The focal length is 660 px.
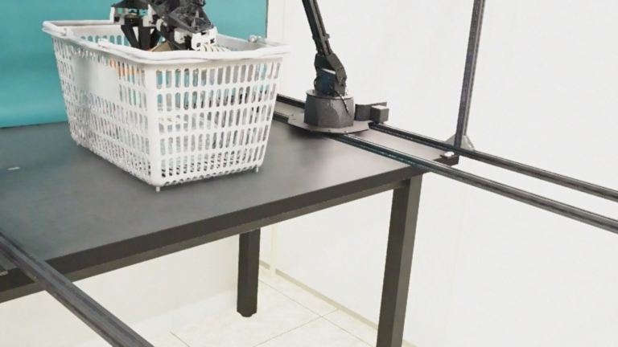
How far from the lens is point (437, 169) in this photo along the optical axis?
1414 millimetres

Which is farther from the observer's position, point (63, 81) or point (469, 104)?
point (469, 104)

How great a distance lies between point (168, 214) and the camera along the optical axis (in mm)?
1098

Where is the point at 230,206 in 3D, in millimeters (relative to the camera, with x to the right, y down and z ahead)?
(-136, 58, 1151)

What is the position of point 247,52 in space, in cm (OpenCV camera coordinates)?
(-10.8, -21.2, 116.0)

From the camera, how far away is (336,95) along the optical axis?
1632mm

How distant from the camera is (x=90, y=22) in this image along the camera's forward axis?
1.45 metres

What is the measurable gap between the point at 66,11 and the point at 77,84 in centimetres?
35.1

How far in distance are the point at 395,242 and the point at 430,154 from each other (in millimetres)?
251

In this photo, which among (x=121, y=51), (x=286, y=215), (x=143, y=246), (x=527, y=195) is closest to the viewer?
(x=143, y=246)

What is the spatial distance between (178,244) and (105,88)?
0.32 m

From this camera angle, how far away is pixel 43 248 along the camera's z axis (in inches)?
37.32

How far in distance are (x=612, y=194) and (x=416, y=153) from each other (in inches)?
17.18

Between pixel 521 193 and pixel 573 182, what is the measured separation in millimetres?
170

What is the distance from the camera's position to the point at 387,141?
1.64 meters

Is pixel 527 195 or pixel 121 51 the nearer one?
pixel 121 51

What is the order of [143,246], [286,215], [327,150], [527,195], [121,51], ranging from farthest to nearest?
1. [327,150]
2. [286,215]
3. [527,195]
4. [121,51]
5. [143,246]

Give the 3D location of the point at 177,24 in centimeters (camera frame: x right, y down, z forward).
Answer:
(-22.9, -26.0, 115.8)

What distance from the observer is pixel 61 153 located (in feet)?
4.51

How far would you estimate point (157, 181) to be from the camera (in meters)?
1.18

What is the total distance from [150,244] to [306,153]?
1.816ft

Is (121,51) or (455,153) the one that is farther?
(455,153)

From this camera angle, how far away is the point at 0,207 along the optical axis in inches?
42.57
